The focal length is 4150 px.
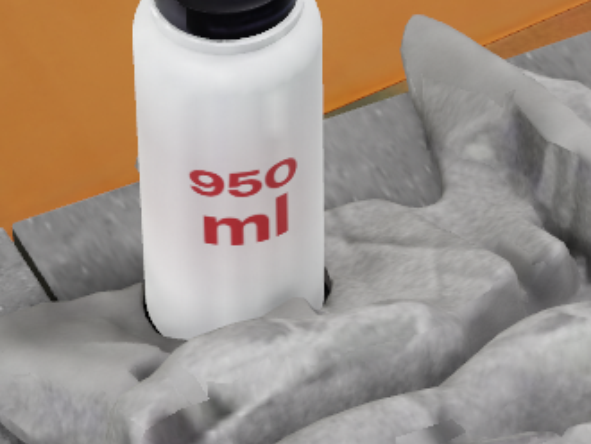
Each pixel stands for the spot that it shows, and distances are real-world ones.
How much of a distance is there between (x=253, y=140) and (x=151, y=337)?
156 mm

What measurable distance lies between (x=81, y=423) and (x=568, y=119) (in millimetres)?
303

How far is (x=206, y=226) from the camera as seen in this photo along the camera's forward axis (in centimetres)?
202.2

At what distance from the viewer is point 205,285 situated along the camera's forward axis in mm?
2053

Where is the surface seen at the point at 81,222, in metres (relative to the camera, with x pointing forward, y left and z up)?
(2.167, 0.112, 0.000)

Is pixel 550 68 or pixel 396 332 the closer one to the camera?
pixel 396 332

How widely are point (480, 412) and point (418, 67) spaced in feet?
1.043

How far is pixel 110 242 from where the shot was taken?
7.076ft

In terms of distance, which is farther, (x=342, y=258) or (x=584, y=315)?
(x=342, y=258)

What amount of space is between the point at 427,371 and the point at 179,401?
130mm

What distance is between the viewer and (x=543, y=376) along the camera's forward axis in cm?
196.4

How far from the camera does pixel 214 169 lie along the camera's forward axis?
1.993 m

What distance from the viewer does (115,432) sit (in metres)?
1.984

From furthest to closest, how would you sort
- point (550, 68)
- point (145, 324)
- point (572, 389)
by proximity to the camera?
point (550, 68) → point (145, 324) → point (572, 389)

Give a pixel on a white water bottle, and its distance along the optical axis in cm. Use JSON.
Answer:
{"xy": [208, 111], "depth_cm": 196.6}

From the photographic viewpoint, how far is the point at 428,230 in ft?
6.956

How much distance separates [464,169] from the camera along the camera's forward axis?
2179mm

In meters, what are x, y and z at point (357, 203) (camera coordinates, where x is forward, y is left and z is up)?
(2.164, -0.032, 0.010)
